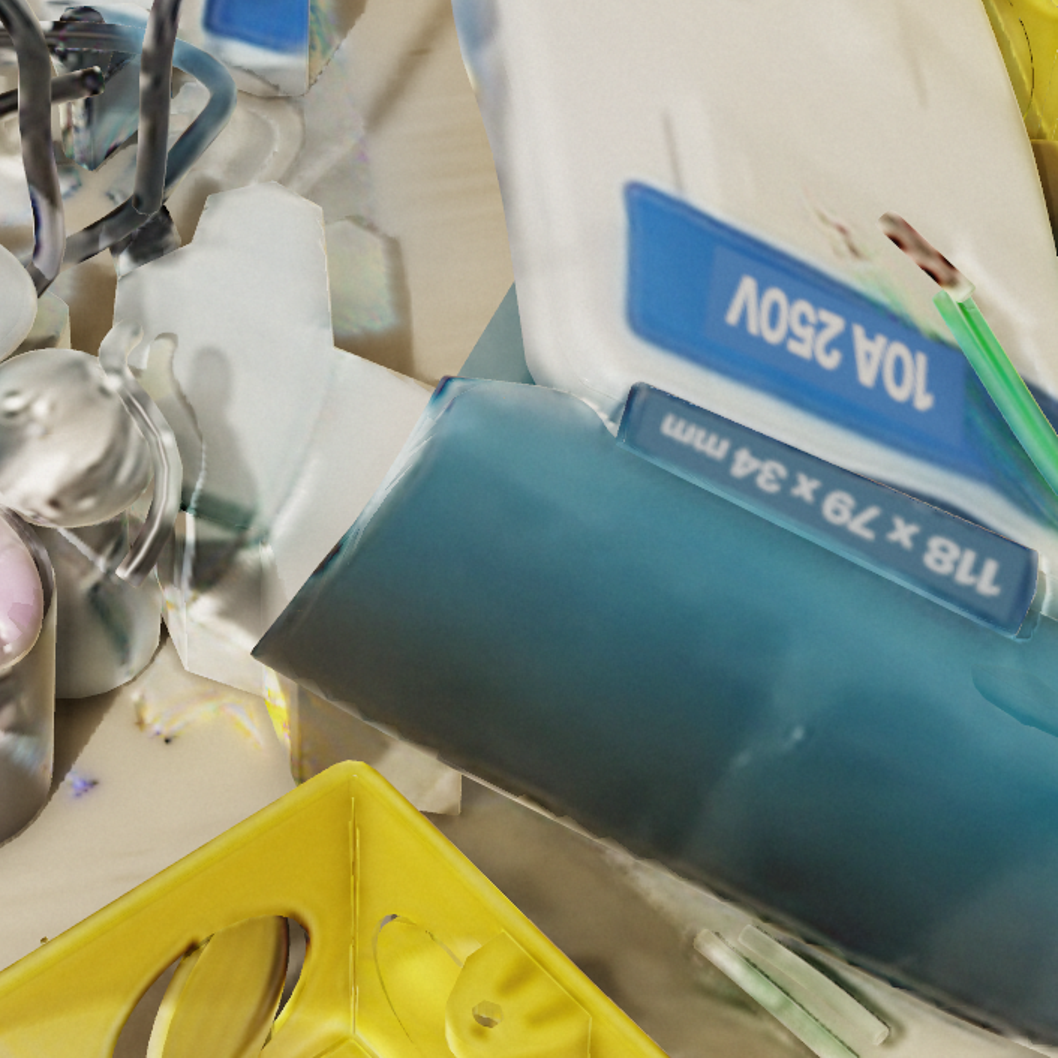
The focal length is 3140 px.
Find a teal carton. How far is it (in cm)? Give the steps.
Pixel: (508, 586)
Edge pixels: (647, 867), (851, 470)
Apparent span = √((851 - 647)² + (867 - 470)²) = 446 px
Physical span ≈ 4.6 cm
Depth = focal length × physical span / apparent span = 3140 × 4.6 / 446 = 32.4 cm
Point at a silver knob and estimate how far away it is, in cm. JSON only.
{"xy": [95, 418], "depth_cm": 35.1}
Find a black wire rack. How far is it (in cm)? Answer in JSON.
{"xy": [134, 225], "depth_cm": 39.7}
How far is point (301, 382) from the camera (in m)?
0.371
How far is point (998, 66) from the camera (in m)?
0.393
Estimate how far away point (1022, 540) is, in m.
0.334
